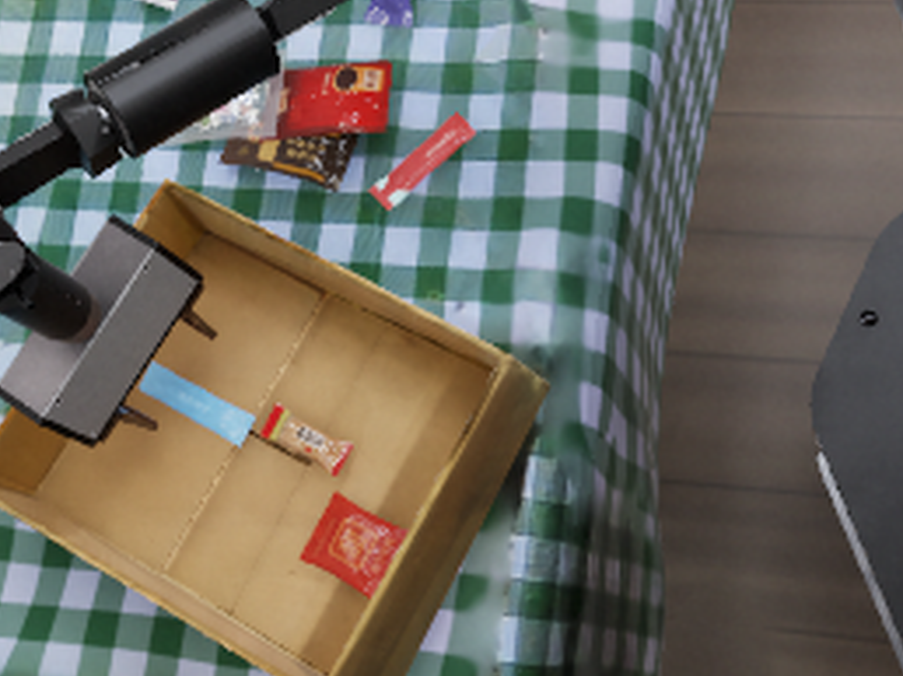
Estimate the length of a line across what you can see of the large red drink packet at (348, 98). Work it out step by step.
True size ≈ 9.1 cm
Opposite edges: (280, 104), (388, 95)
Apparent size = √((388 - 280)² + (104 - 95)²) = 108 px
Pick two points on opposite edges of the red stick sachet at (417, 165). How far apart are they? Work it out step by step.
True size ≈ 9.4 cm
Opposite edges: (379, 199), (467, 123)
Apparent size = √((467 - 379)² + (199 - 123)²) = 116 px
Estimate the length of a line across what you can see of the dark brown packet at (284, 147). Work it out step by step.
True size ≈ 9.8 cm
Opposite edges: (238, 136), (349, 163)
Apparent size = √((349 - 238)² + (163 - 136)²) = 114 px
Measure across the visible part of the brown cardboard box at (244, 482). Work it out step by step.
True size ≈ 27.0 cm
Opposite edges: (168, 610), (365, 280)
Apparent size = √((365 - 168)² + (610 - 280)²) = 384 px
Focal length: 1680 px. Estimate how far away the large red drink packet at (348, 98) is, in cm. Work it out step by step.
Depth = focal length × true size / apparent size = 1680 × 9.1 / 108 = 141.6 cm
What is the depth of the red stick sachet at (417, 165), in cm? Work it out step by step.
Depth = focal length × true size / apparent size = 1680 × 9.4 / 116 = 136.1 cm
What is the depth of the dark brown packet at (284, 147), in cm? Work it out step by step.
Depth = focal length × true size / apparent size = 1680 × 9.8 / 114 = 144.4 cm
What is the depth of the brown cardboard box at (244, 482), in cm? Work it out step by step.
Depth = focal length × true size / apparent size = 1680 × 27.0 / 384 = 118.1 cm
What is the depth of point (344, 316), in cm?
130.4
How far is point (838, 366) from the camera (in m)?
1.278
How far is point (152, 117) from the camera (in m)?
1.032
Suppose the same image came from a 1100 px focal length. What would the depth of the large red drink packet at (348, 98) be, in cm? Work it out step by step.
Depth = focal length × true size / apparent size = 1100 × 9.1 / 108 = 92.7 cm
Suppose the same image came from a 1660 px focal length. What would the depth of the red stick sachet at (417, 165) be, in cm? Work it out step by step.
Depth = focal length × true size / apparent size = 1660 × 9.4 / 116 = 134.5 cm
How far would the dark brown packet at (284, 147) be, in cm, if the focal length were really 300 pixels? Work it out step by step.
Depth = focal length × true size / apparent size = 300 × 9.8 / 114 = 25.8 cm
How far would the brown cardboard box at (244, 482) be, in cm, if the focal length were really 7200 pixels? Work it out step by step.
Depth = focal length × true size / apparent size = 7200 × 27.0 / 384 = 506.2 cm
